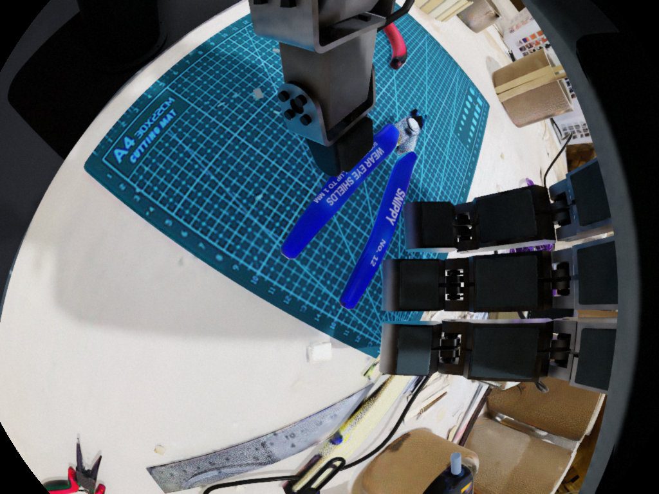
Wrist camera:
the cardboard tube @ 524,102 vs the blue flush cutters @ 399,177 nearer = The blue flush cutters.
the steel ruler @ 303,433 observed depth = 5 inches.
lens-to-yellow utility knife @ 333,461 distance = 5 inches.
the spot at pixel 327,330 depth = 5 inches.
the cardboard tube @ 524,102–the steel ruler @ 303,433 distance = 16 inches.
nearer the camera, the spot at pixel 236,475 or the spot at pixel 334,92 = The spot at pixel 334,92.
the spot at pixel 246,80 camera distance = 5 inches.
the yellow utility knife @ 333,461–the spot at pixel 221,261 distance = 5 inches.
